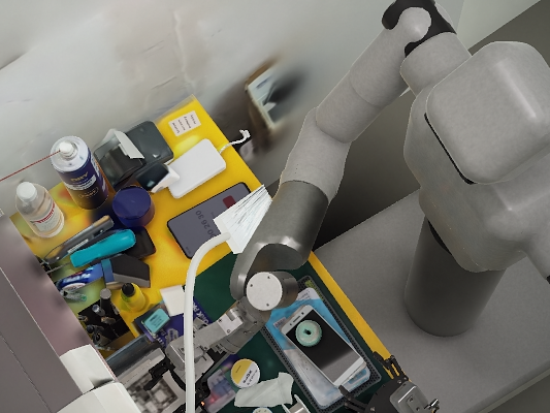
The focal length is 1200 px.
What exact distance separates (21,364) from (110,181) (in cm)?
62.0

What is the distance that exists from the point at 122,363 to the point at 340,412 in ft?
1.228

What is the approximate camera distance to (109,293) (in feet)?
6.427

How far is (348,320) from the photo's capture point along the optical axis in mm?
2059

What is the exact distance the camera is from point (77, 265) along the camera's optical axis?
2.078 metres

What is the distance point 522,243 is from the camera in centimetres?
166.3

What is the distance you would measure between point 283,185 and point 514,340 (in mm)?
847

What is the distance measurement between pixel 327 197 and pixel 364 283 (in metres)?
0.692

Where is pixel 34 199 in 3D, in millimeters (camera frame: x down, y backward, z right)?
(-11, -1989, -401)

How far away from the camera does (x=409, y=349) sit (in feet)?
8.311

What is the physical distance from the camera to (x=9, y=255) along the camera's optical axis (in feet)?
5.557

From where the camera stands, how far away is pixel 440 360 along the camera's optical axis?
252.3cm

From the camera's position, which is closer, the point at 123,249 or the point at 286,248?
the point at 286,248

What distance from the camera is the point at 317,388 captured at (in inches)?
78.31

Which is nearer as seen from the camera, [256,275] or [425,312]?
[256,275]

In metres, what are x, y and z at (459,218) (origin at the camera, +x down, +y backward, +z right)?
(0.017, -1.743, 0.269)

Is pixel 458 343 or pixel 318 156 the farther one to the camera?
pixel 458 343
